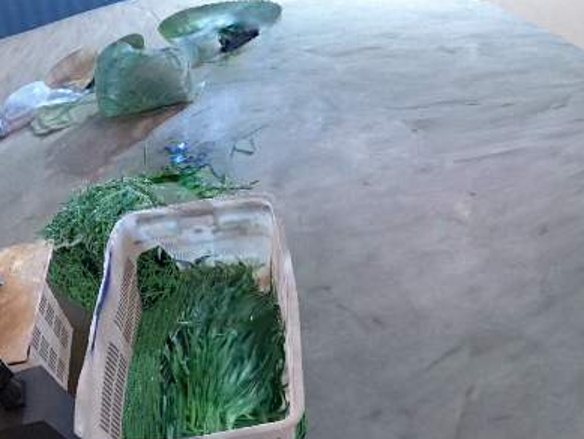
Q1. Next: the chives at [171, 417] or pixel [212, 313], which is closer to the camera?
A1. The chives at [171, 417]

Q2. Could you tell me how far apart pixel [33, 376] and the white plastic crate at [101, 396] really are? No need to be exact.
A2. About 16 cm

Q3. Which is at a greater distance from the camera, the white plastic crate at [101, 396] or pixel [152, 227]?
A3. Pixel [152, 227]

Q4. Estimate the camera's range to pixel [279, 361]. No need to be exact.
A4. About 102 cm

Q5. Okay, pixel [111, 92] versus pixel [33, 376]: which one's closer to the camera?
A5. Pixel [33, 376]

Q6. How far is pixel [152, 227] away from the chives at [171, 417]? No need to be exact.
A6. About 55 cm

